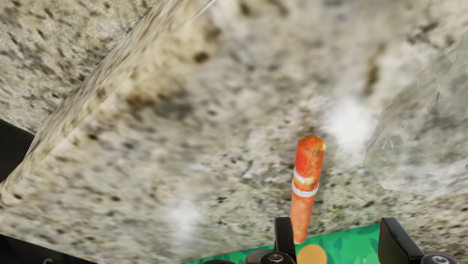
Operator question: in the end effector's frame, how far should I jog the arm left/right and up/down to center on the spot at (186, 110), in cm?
Left: 7.9 cm / up: 5.3 cm
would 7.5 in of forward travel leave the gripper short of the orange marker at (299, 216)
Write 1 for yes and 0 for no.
0
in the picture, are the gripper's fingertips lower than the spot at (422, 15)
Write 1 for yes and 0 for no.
1
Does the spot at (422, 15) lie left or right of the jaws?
Right
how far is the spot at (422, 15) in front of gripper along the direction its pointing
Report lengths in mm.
29 mm
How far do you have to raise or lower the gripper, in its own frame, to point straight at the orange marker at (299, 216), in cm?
Down: 3.5 cm
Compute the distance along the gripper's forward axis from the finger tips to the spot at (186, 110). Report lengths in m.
0.061 m
